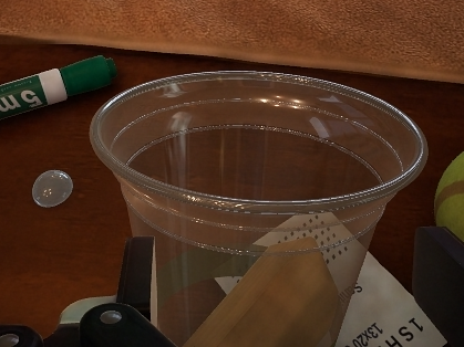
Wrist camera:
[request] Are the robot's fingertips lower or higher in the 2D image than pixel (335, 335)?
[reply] Higher.
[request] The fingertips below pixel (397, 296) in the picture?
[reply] No.
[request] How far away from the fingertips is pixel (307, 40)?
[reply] 19.3 centimetres.
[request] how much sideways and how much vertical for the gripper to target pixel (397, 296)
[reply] 6.5 centimetres to the right and 5.5 centimetres down.
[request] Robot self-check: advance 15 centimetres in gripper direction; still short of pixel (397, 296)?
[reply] No.
